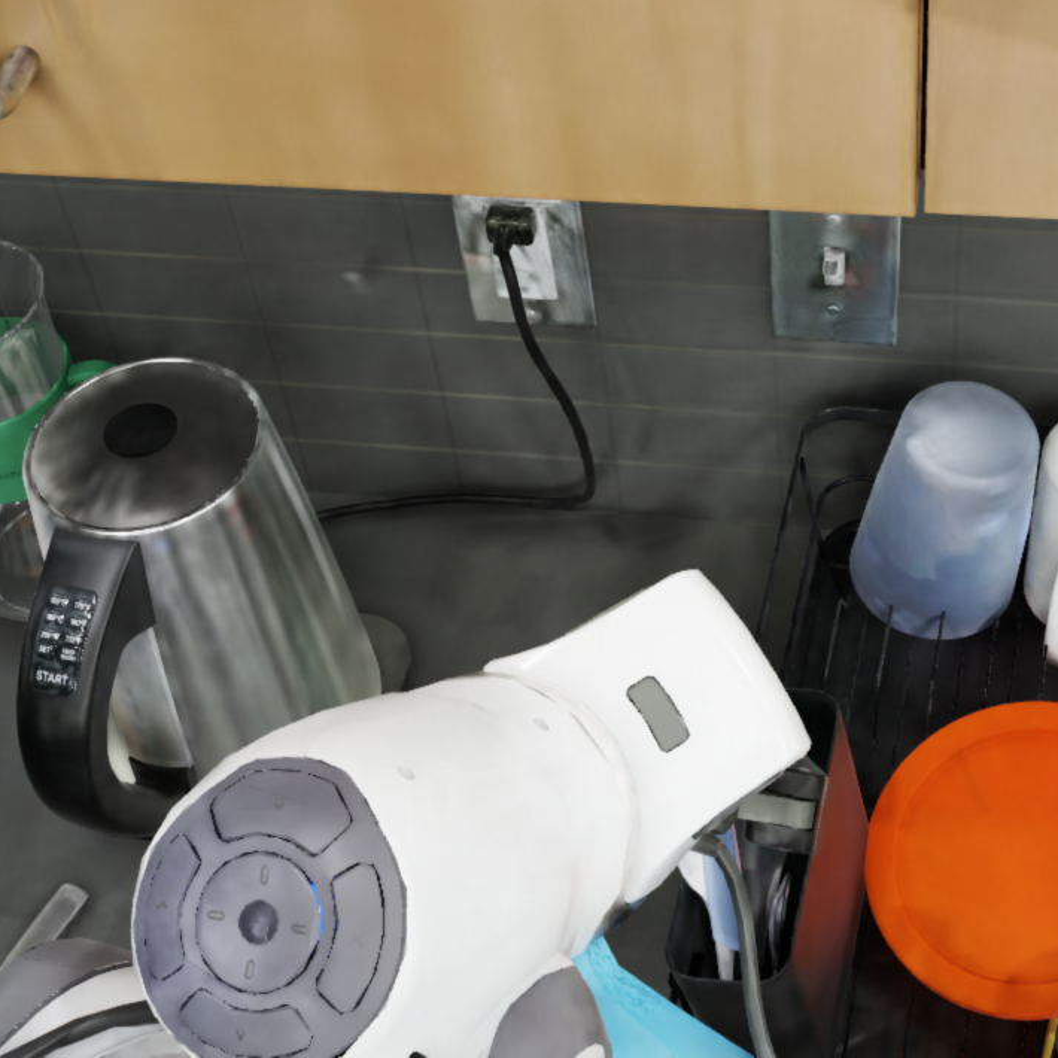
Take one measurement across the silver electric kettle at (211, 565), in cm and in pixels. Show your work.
Physical span ≈ 16.4 cm
Opposite edges: (21, 650), (318, 518)
Span in pixels = √((318 − 21)² + (650 − 518)²) = 325 px
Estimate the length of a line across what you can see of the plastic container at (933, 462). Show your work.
Physical span ≈ 8.1 cm
Opposite edges: (871, 490), (1028, 529)
Span in pixels = √((1028 − 871)² + (529 − 490)²) = 162 px
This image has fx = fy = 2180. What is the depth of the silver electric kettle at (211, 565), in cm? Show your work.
Depth = focal length × physical span ÷ span in pixels = 2180 × 16.4 ÷ 325 = 110.0 cm
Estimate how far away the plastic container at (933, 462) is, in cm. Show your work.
Depth = focal length × physical span ÷ span in pixels = 2180 × 8.1 ÷ 162 = 109.0 cm
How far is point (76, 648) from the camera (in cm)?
98.7
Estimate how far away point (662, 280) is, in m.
1.15
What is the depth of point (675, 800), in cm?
61.2
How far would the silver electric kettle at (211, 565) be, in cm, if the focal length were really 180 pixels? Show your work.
Depth = focal length × physical span ÷ span in pixels = 180 × 16.4 ÷ 325 = 9.1 cm
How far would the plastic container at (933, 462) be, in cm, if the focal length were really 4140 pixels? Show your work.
Depth = focal length × physical span ÷ span in pixels = 4140 × 8.1 ÷ 162 = 207.0 cm
